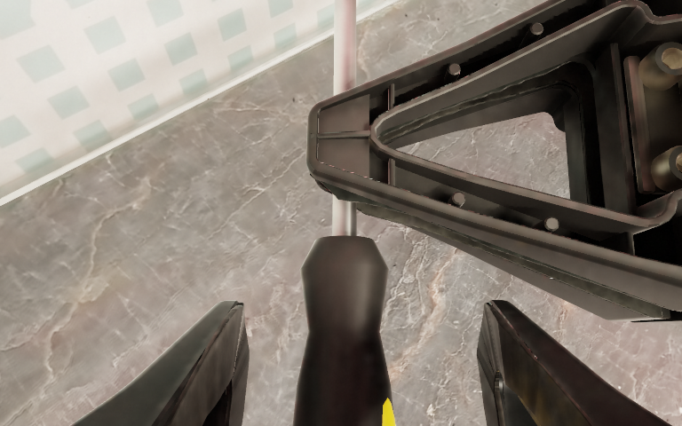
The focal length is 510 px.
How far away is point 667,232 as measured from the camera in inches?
3.83

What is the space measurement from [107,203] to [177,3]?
0.201 meters

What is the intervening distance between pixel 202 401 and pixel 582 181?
9.0 centimetres

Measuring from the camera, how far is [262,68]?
0.607m

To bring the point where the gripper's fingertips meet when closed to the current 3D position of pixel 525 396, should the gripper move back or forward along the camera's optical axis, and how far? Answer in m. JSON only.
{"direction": "back", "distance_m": 0.025}

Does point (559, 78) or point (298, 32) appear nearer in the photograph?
point (559, 78)

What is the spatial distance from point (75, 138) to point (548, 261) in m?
0.546

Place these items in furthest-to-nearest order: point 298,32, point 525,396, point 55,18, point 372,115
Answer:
1. point 298,32
2. point 55,18
3. point 372,115
4. point 525,396

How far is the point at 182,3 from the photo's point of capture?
0.493 m

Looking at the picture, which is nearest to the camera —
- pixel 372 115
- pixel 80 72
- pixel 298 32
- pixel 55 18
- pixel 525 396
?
pixel 525 396

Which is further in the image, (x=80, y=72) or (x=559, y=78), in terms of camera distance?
(x=80, y=72)

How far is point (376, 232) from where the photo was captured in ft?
1.553

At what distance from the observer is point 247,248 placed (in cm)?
46.7

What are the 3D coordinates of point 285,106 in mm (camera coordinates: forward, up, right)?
(542, 112, -58)

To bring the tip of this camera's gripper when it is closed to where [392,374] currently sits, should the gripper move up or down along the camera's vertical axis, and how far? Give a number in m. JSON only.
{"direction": "down", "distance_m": 0.107}

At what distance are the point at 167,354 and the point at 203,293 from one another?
15.16 inches

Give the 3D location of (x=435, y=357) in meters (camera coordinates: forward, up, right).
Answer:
(0.421, -0.118, 0.077)

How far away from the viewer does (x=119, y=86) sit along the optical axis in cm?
51.9

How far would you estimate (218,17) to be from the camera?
1.734 feet

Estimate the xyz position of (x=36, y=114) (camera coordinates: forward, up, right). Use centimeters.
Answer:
(48.7, 9.4, -28.8)

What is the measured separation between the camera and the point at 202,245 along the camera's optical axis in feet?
1.536

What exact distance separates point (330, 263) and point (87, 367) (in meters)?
0.399

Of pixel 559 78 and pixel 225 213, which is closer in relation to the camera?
pixel 559 78

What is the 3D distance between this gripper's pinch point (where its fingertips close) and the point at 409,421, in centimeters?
33.1

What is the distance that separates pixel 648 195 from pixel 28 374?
46.5 cm

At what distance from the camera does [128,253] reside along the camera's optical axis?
0.465 metres

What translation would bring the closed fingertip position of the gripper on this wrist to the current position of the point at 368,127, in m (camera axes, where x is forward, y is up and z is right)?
(0.001, 0.041, 0.002)
